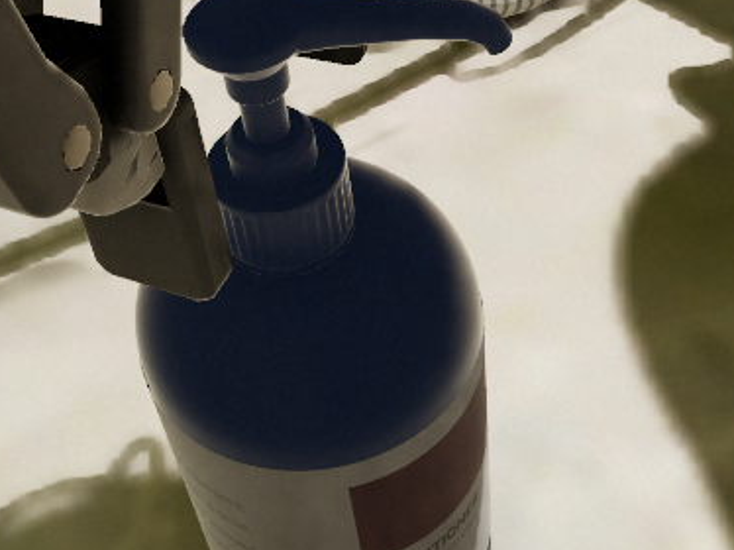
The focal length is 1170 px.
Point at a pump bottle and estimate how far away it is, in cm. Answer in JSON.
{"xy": [344, 448], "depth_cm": 21.5}
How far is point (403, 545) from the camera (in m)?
0.243
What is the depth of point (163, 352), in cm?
22.4
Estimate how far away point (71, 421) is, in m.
0.381
